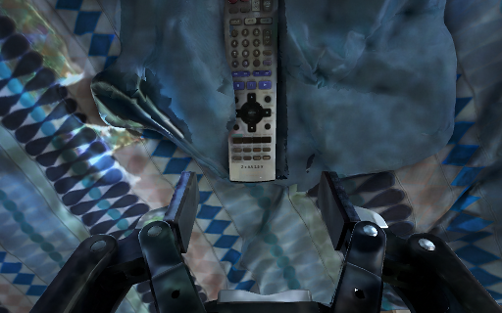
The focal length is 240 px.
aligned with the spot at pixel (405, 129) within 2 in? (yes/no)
No
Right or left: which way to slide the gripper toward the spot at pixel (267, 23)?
Right
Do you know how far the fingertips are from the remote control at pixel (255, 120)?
Approximately 4.5 in
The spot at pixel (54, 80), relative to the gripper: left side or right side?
Left
